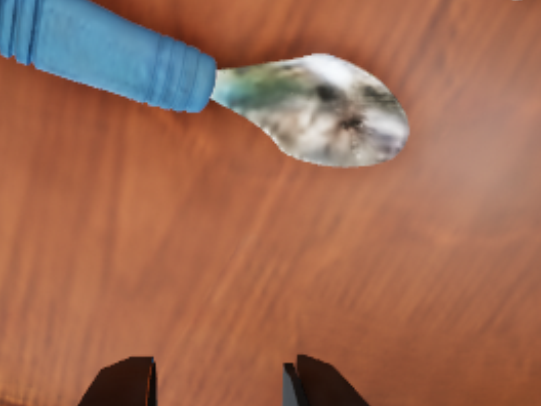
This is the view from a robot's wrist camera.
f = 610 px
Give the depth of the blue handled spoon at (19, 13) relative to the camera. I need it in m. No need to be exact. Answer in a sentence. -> The range from the camera to the blue handled spoon at (19, 13) is 0.15m.
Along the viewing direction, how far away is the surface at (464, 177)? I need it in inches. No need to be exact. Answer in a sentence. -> Seen from the camera, the surface at (464, 177) lies at a depth of 8in.
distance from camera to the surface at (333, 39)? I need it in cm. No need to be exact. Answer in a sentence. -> The surface at (333, 39) sits 17cm from the camera.
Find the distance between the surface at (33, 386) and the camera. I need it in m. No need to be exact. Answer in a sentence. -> The range from the camera to the surface at (33, 386) is 0.23m.
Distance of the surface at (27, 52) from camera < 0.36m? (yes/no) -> Yes
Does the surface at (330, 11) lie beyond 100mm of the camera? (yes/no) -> Yes
